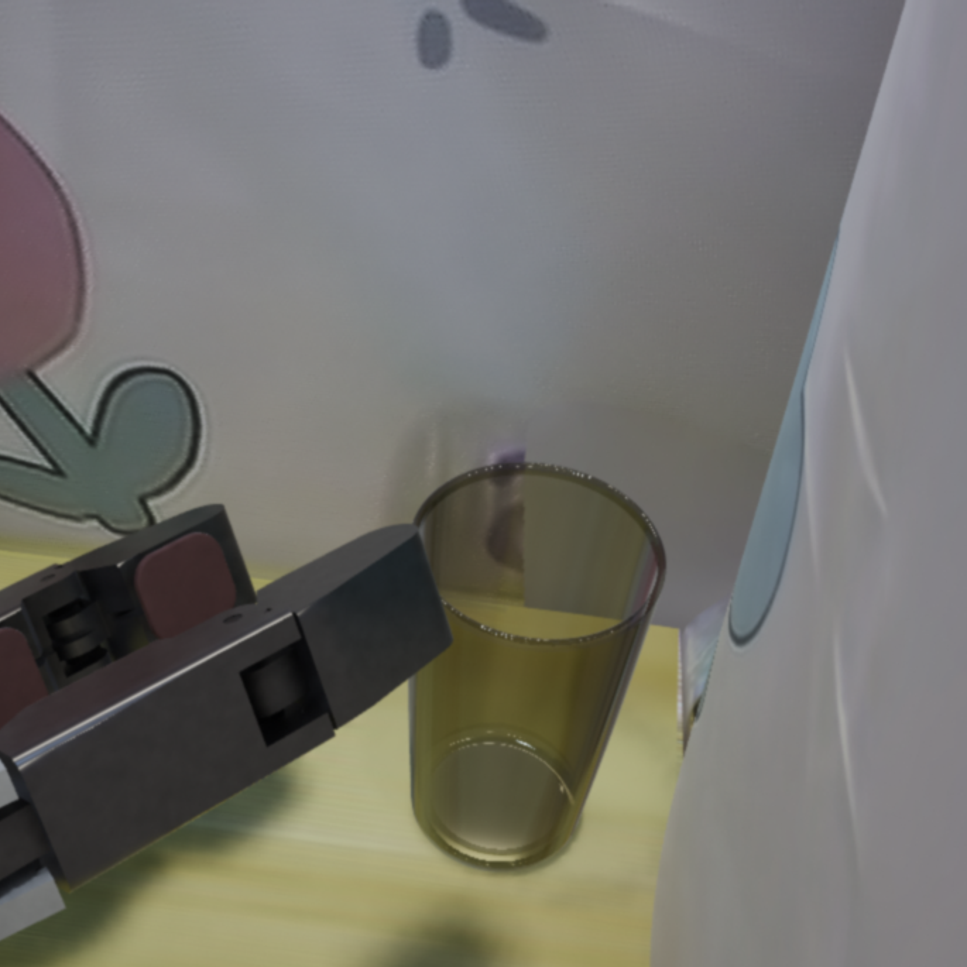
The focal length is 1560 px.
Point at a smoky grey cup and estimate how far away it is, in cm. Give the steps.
Position in the image: (590, 572)
Edge pixels: (530, 867), (541, 463)
Size in pixels = sqrt((541 - 530)^2 + (867 - 463)^2) = 404 px
Real size ≈ 14.9 cm
Depth = focal length * real size / size in pixels = 1560 * 14.9 / 404 = 57.5 cm
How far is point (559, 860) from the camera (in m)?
0.58
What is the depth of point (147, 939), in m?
0.54
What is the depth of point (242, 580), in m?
0.50
